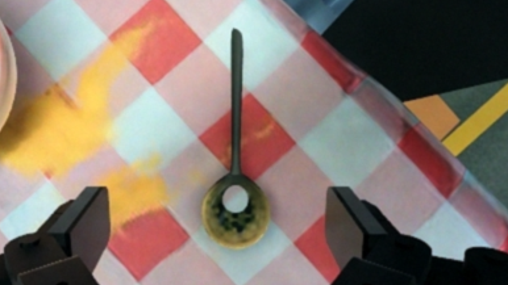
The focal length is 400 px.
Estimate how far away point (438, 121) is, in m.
0.940
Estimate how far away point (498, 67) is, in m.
0.339
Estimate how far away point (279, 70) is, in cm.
23.4
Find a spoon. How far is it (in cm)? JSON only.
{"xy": [248, 225], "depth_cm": 22.7}
